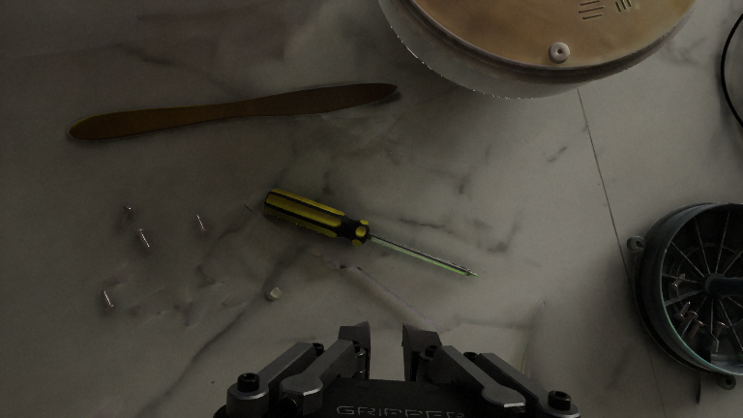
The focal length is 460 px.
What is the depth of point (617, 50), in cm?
22.8
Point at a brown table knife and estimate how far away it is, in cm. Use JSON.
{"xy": [271, 103], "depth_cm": 31.5}
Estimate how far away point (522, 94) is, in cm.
26.4
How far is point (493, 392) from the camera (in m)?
0.120
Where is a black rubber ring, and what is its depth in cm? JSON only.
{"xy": [728, 100], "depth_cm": 33.0}
